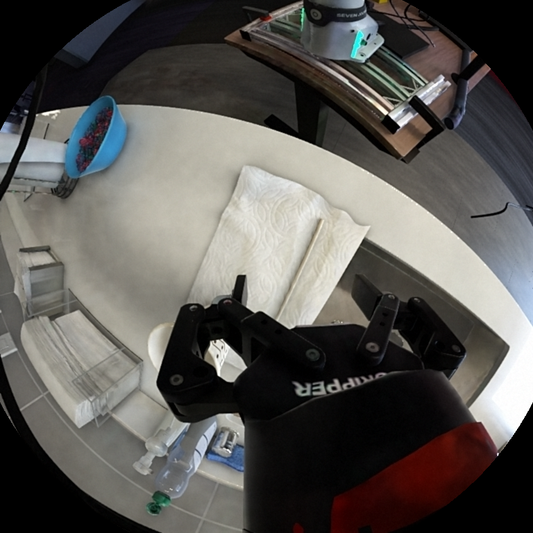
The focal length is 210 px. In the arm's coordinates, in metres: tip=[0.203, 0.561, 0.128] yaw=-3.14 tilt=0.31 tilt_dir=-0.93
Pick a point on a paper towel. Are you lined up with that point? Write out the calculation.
Paper towel: pixel (271, 223)
Spot straight below the gripper: (299, 263)
Error right in the image ~ -0.037 m
Error up in the image ~ 0.052 m
Image right, in the arm's axes = (cos(yaw), sin(yaw)) = (cos(-3.14), sin(-3.14)) = (-1.000, -0.002)
Image up, in the arm's axes = (-sin(yaw), cos(yaw)) = (0.002, -1.000)
Move = error right * image right + error up * image up = -0.037 * (-1.000, -0.002) + 0.052 * (0.002, -1.000) = (0.037, -0.052) m
Goal = tip + move = (0.203, 0.561) + (0.037, -0.052) = (0.240, 0.509) m
Distance to move = sqrt(0.037**2 + (-0.052)**2) = 0.064 m
Lined up (within 0.02 m)? 0.064 >= 0.02, so no
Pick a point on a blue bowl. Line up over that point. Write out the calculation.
Blue bowl: pixel (114, 139)
Spot straight below the gripper: (299, 263)
Error right in the image ~ -0.315 m
Error up in the image ~ 0.222 m
Image right, in the arm's axes = (cos(yaw), sin(yaw)) = (cos(-3.14), sin(-3.14)) = (-1.000, -0.002)
Image up, in the arm's axes = (-sin(yaw), cos(yaw)) = (0.002, -1.000)
Move = error right * image right + error up * image up = -0.315 * (-1.000, -0.002) + 0.222 * (0.002, -1.000) = (0.315, -0.221) m
Goal = tip + move = (0.203, 0.561) + (0.315, -0.221) = (0.518, 0.340) m
Distance to move = sqrt(0.315**2 + (-0.221)**2) = 0.385 m
Lined up before moving (within 0.02 m)? 0.385 >= 0.02, so no
